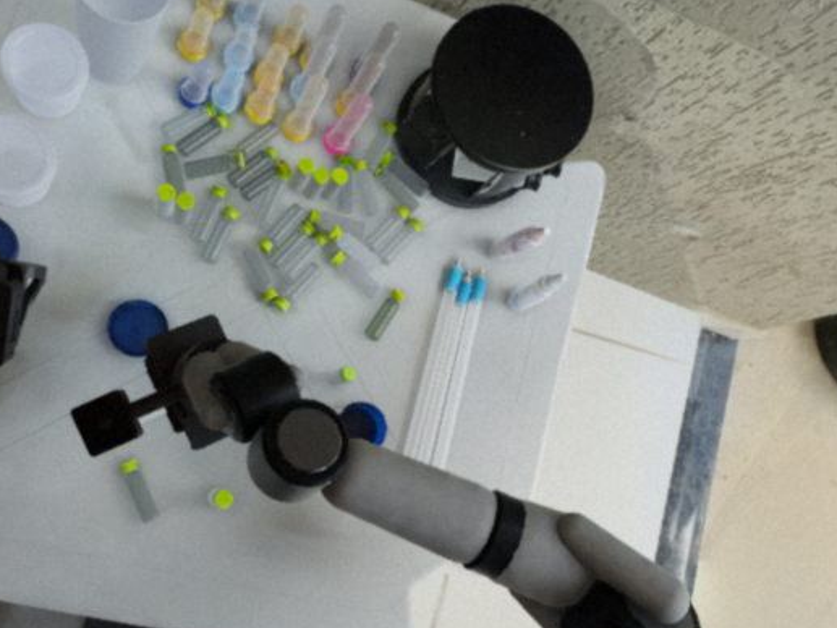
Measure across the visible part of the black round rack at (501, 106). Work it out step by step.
Real span ≈ 22.5 cm
Opposite edges: (422, 177), (566, 34)
Span in the image = √((566 − 422)² + (177 − 34)²) = 203 px
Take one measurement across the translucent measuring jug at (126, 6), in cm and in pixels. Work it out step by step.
Real span ≈ 8.7 cm
Opposite edges: (76, 6), (167, 6)
Span in the image = 167 − 76 = 91 px
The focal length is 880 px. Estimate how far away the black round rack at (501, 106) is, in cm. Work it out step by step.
Distance = focal length × real span ÷ span in the image = 880 × 22.5 ÷ 203 = 97.5 cm
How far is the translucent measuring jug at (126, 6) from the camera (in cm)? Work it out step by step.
Distance = focal length × real span ÷ span in the image = 880 × 8.7 ÷ 91 = 84.1 cm
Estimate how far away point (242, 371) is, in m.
0.64
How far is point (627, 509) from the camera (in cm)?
185.7
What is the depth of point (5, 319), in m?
0.61
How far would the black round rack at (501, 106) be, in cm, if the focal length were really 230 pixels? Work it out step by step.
Distance = focal length × real span ÷ span in the image = 230 × 22.5 ÷ 203 = 25.5 cm
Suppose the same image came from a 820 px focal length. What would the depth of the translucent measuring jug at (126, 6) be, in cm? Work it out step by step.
Distance = focal length × real span ÷ span in the image = 820 × 8.7 ÷ 91 = 78.4 cm
